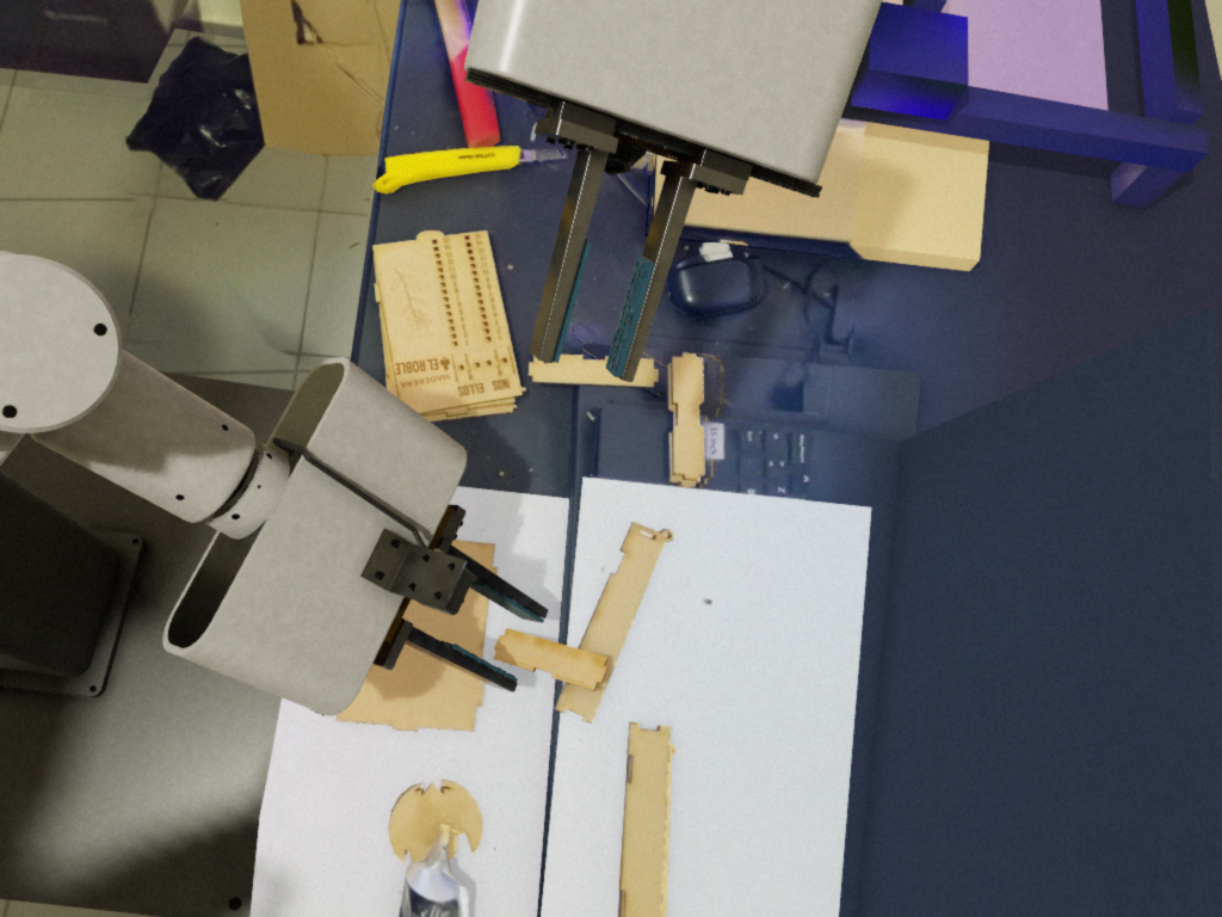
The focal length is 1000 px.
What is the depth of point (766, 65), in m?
0.408
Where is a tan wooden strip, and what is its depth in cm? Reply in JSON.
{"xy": [574, 672], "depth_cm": 60.0}
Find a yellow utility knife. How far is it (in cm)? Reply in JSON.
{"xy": [513, 154], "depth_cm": 75.1}
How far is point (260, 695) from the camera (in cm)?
106.3
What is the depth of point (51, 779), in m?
1.015
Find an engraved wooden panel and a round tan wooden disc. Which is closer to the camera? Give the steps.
Engraved wooden panel: at (431, 271), depth ≈ 71.1 cm
Round tan wooden disc: at (408, 832), depth ≈ 59.3 cm
Depths: 59.3 < 71.1
Closer: round tan wooden disc
